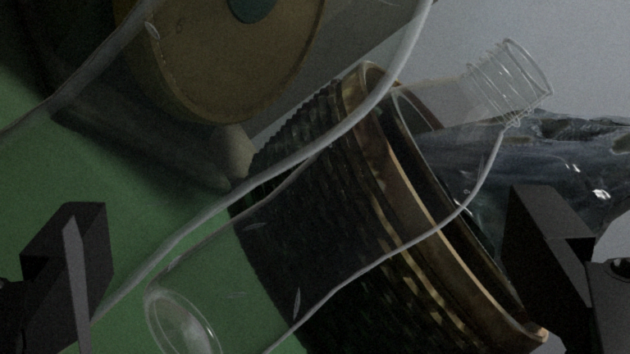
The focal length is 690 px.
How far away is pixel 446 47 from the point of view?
2.643 feet

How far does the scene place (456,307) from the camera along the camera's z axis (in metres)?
0.481

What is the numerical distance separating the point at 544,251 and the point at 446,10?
2.484 feet

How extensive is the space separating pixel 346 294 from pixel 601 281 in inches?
15.43

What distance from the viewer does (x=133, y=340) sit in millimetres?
299

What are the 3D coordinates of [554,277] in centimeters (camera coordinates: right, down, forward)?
(3.4, 1.4, 9.7)

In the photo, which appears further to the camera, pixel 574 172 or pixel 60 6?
pixel 574 172

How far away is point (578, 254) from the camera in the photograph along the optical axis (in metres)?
0.104

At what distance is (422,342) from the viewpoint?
0.479m

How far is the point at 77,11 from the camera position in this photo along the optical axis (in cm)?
41.4

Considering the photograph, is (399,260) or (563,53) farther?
(563,53)

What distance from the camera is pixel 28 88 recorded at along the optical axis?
38.2 cm

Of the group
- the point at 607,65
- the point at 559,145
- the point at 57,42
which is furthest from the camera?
the point at 607,65

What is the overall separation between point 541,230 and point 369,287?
1.229 feet

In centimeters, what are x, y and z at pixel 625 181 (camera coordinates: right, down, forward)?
(21.5, 0.3, 47.8)

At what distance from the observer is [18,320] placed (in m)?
0.089

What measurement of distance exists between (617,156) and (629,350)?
1.453 ft
